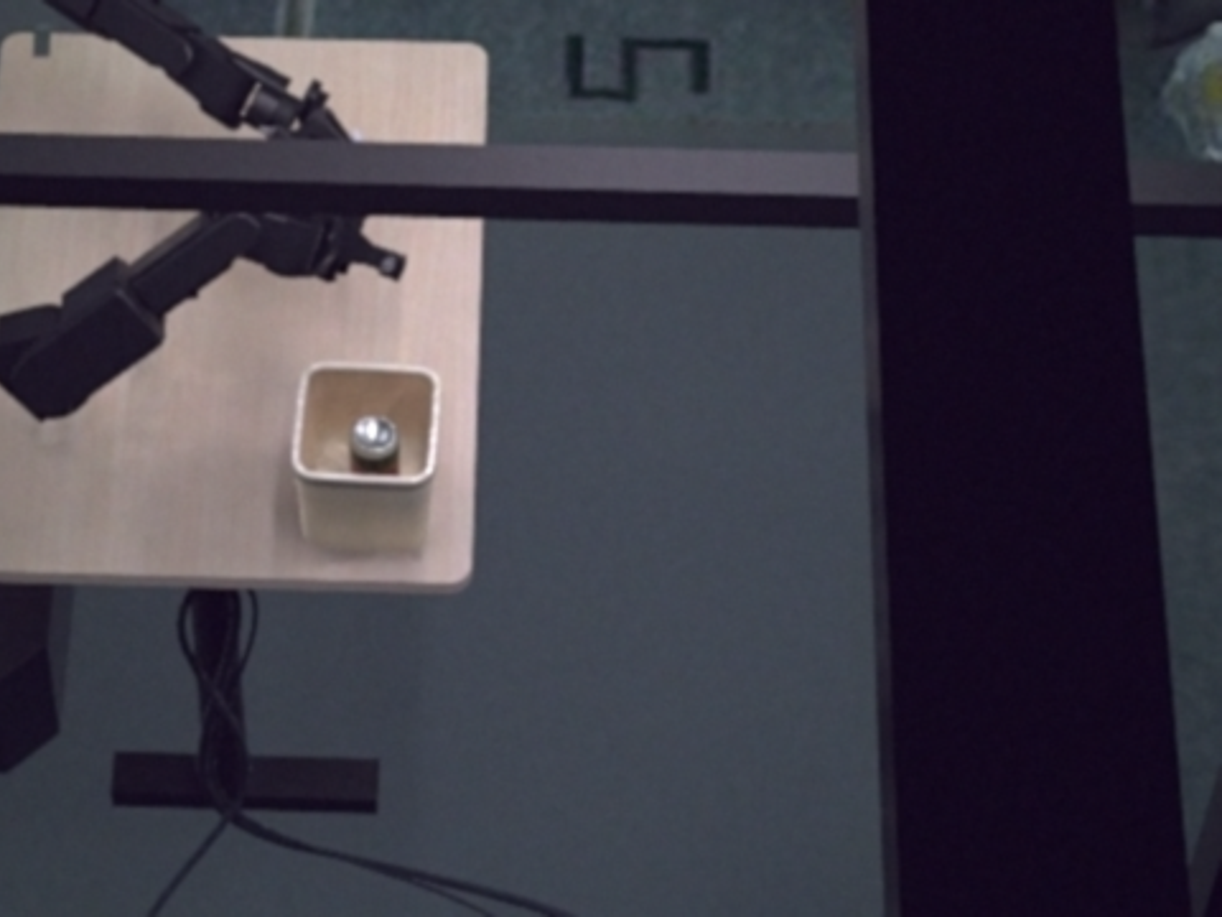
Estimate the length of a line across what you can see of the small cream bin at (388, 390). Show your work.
Actual size ~ 21.0 cm
Edges: (358, 549), (371, 364)
Apparent size = sqrt((371 - 358)**2 + (549 - 364)**2) = 185 px
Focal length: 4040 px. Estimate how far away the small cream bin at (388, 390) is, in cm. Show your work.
Distance = focal length * actual size / apparent size = 4040 * 21.0 / 185 = 458.6 cm
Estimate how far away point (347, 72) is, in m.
4.966
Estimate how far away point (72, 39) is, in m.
5.000
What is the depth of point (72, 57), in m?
4.983
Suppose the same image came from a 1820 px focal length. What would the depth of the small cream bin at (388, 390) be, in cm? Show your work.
Distance = focal length * actual size / apparent size = 1820 * 21.0 / 185 = 206.6 cm
